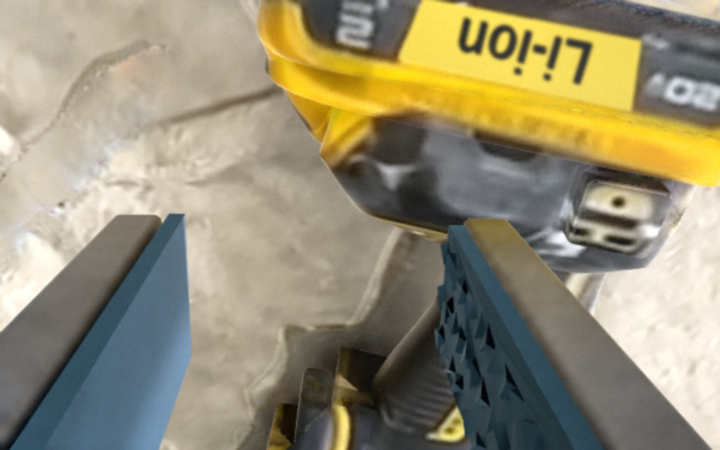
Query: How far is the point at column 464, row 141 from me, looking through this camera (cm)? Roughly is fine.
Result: ~15cm.
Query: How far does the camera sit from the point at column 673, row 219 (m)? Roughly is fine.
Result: ~0.16m.
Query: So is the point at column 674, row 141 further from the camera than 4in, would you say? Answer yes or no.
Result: Yes.
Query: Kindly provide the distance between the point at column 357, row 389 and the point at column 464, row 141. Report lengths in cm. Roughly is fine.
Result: ~10cm.
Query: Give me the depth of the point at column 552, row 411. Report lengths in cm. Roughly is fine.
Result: ~5cm.
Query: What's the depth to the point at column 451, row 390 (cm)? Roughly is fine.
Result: ~8cm.
